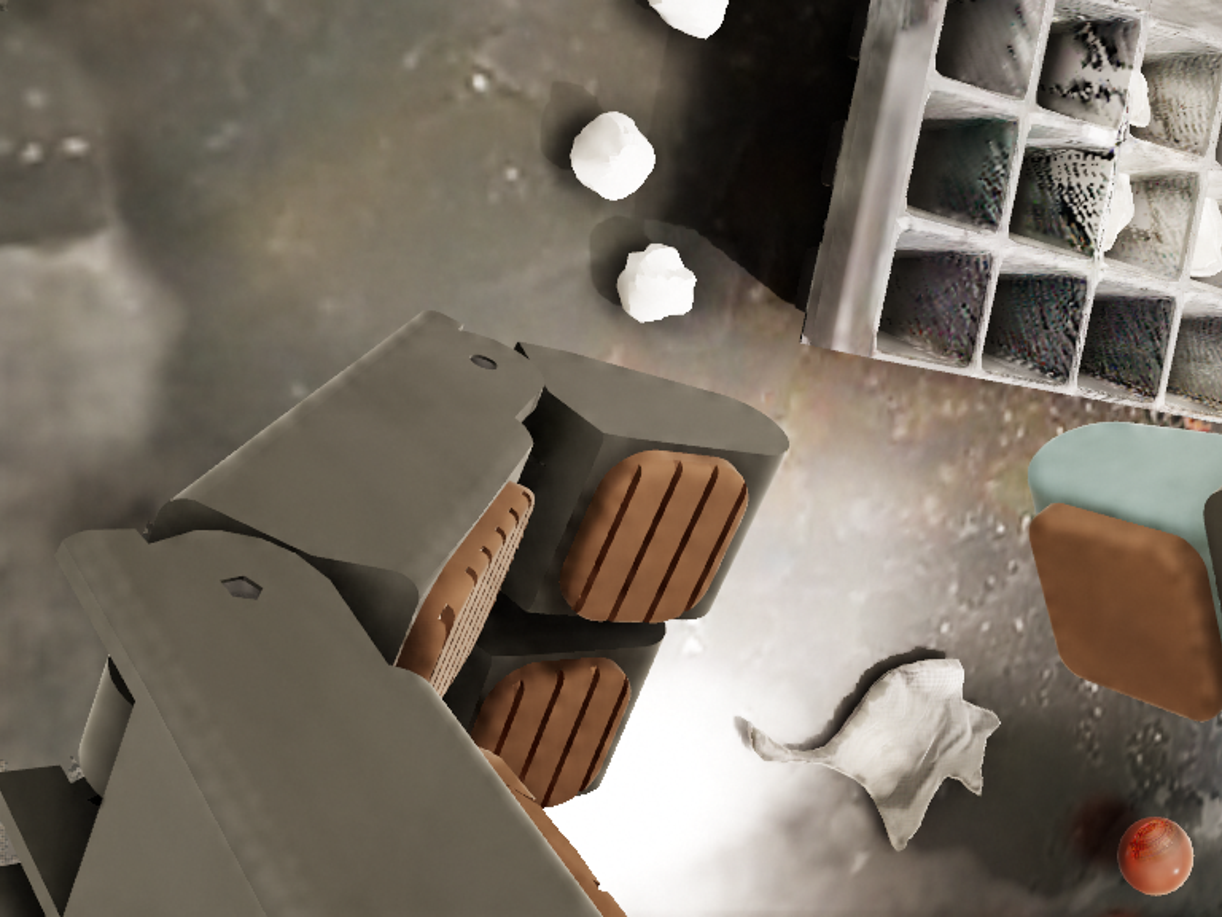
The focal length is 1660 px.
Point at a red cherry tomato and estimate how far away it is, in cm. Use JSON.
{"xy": [1162, 855], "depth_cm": 42.5}
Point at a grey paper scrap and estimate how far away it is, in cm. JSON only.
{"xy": [952, 733], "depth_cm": 38.9}
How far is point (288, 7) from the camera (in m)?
0.28
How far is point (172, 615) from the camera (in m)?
0.10
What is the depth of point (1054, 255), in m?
0.34
